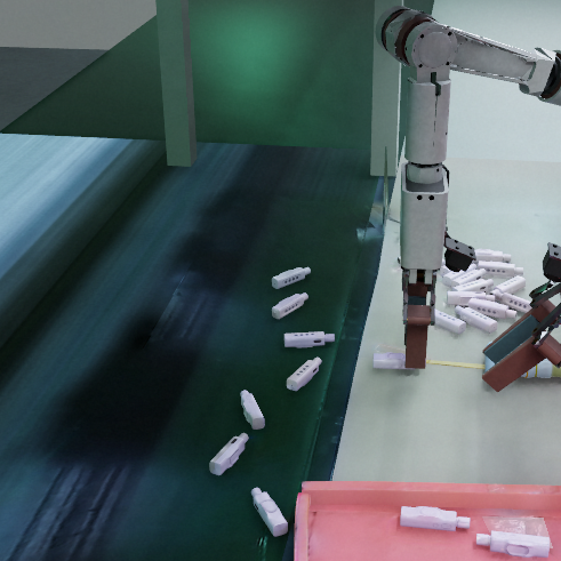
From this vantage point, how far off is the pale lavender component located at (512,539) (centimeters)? ~79.8 cm
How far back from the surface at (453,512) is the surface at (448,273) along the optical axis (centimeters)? ~42.3 cm
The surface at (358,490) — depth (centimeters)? ~85.5 cm
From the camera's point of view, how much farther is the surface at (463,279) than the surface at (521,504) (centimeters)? ~39.0 cm
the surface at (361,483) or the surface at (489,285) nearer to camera the surface at (361,483)
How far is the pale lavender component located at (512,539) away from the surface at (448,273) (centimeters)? ~50.4 cm
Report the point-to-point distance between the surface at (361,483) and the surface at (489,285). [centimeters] ~45.3 cm
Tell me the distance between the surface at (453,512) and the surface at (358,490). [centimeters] ~8.1 cm
